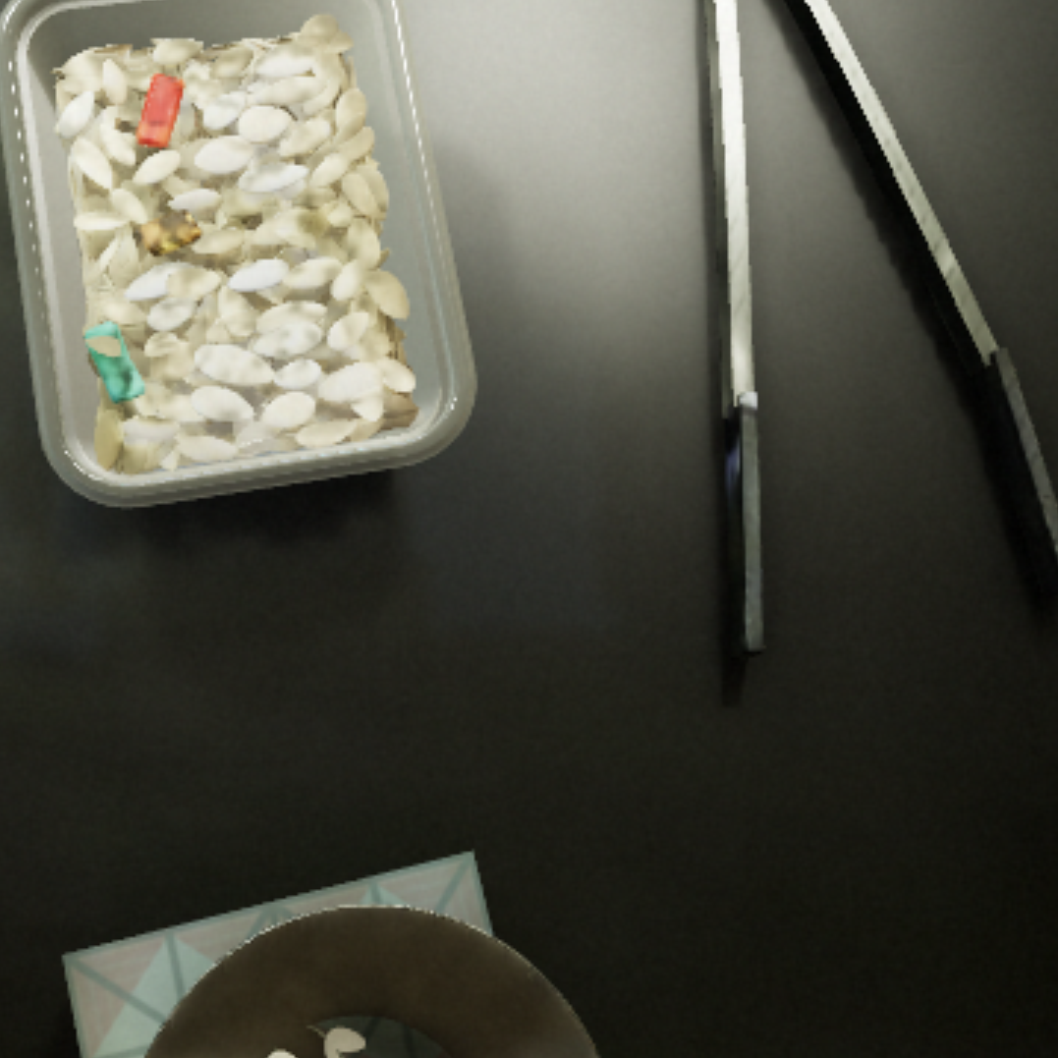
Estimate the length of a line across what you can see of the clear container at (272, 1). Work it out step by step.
Physical size ≈ 13.7 cm
Edge pixels: (14, 251), (438, 191)
Size in the image = sqrt((438 - 14)^2 + (251 - 191)^2) = 428 px
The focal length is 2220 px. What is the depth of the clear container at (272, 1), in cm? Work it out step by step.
Depth = focal length * physical size / size in the image = 2220 * 13.7 / 428 = 71.1 cm
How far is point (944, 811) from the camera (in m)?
0.75
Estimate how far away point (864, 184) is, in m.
0.81
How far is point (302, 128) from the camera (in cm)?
75.2
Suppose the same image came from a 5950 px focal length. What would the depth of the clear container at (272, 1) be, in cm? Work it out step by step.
Depth = focal length * physical size / size in the image = 5950 * 13.7 / 428 = 190.5 cm
